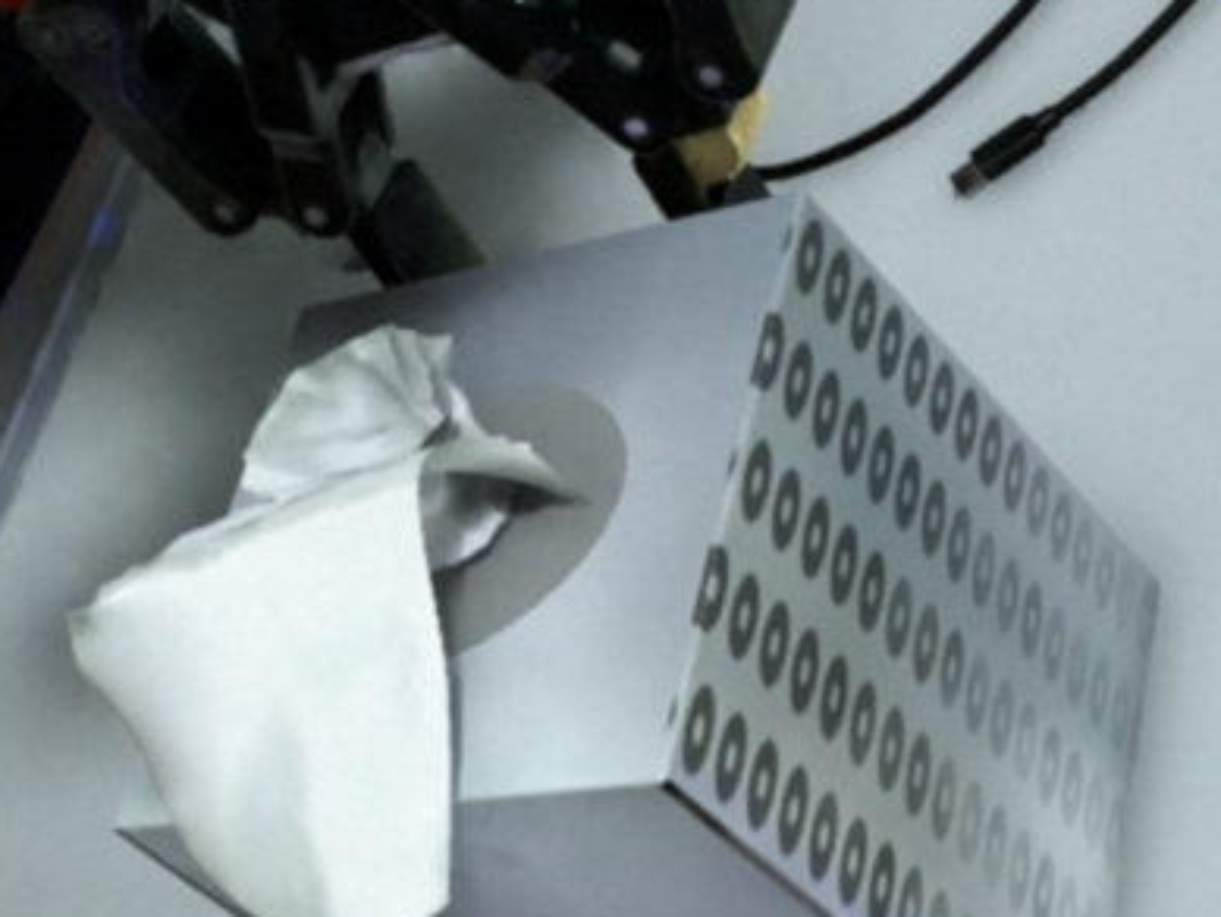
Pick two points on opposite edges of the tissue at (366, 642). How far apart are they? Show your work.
True size ≈ 8.0 cm
Opposite edges: (181, 838), (540, 459)
Size in pixels = √((540 − 181)² + (838 − 459)²) = 522 px
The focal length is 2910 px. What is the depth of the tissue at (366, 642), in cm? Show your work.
Distance = focal length × true size / size in pixels = 2910 × 8.0 / 522 = 44.6 cm
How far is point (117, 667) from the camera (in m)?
0.438
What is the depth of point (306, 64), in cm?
50.6
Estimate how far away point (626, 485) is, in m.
0.459
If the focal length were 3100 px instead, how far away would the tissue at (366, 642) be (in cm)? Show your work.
Distance = focal length × true size / size in pixels = 3100 × 8.0 / 522 = 47.5 cm
